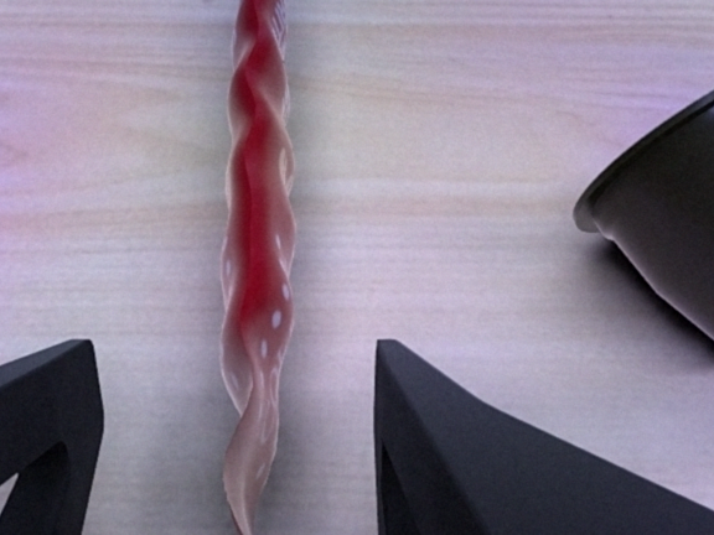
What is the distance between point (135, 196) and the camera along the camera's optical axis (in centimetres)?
16.4

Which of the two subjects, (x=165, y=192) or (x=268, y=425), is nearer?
(x=268, y=425)

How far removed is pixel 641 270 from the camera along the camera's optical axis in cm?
13.6

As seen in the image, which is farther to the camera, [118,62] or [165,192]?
[118,62]

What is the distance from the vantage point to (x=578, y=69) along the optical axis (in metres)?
0.197

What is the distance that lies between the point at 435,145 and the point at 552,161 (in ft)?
0.083

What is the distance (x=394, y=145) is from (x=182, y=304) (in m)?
0.061

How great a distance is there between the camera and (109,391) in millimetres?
133

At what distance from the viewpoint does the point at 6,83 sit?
0.189 m

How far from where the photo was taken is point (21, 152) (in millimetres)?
172

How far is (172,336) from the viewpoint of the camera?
0.141 m

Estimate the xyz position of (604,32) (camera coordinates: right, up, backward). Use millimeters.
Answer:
(63, 60, -208)

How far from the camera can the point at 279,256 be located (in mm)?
120

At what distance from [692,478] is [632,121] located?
8.8 cm

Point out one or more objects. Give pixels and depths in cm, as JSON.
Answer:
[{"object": "red stick sachet", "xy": [246, 318], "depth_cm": 10.5}]

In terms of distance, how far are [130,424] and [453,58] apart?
12.0 cm

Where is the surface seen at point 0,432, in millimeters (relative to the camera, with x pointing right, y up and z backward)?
(-34, -16, -76)

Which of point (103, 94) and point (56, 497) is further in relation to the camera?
point (103, 94)
